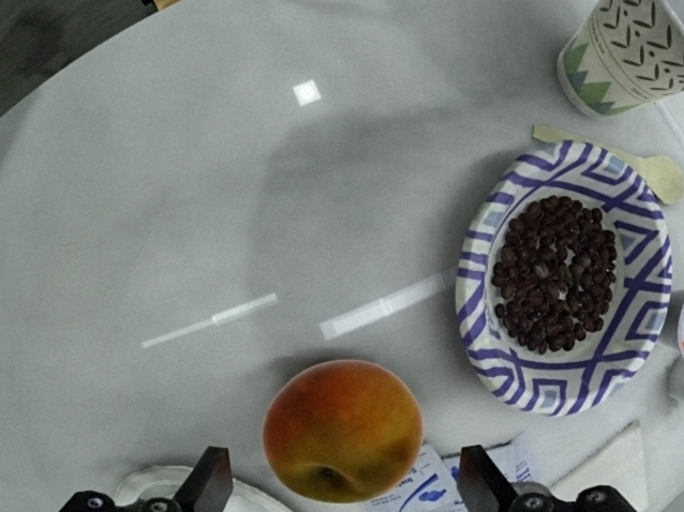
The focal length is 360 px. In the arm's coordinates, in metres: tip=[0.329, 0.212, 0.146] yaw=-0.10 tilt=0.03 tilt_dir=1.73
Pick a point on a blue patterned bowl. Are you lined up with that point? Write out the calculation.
Blue patterned bowl: pixel (637, 320)
Going straight down, the gripper lands at: (343, 401)
Error right in the image ≈ 0.179 m
Error up in the image ≈ 0.034 m
Image right, in the arm's axes = (cos(yaw), sin(yaw)) = (cos(-0.10), sin(-0.10)) = (0.995, -0.100)
Image up, in the arm's axes = (-sin(yaw), cos(yaw)) = (0.100, 0.995)
Move = error right × image right + error up × image up = 0.179 × (0.995, -0.100) + 0.034 × (0.100, 0.995) = (0.182, 0.016) m
New position = tip + move = (0.329, 0.212) + (0.182, 0.016) = (0.511, 0.228) m
Length of the move = √(0.182² + 0.016²) = 0.183 m
Lined up (within 0.02 m)? 0.183 ≥ 0.02, so no
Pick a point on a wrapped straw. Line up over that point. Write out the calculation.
Wrapped straw: pixel (670, 111)
Going straight down, the gripper lands at: (343, 401)
Error right in the image ≈ 0.276 m
Error up in the image ≈ 0.187 m
Image right, in the arm's axes = (cos(yaw), sin(yaw)) = (cos(-0.10), sin(-0.10)) = (0.995, -0.100)
Image up, in the arm's axes = (-sin(yaw), cos(yaw)) = (0.100, 0.995)
Move = error right × image right + error up × image up = 0.276 × (0.995, -0.100) + 0.187 × (0.100, 0.995) = (0.293, 0.158) m
New position = tip + move = (0.329, 0.212) + (0.293, 0.158) = (0.622, 0.370) m
Length of the move = √(0.293² + 0.158²) = 0.333 m
Lined up already (within 0.02 m)? 0.333 ≥ 0.02, so no
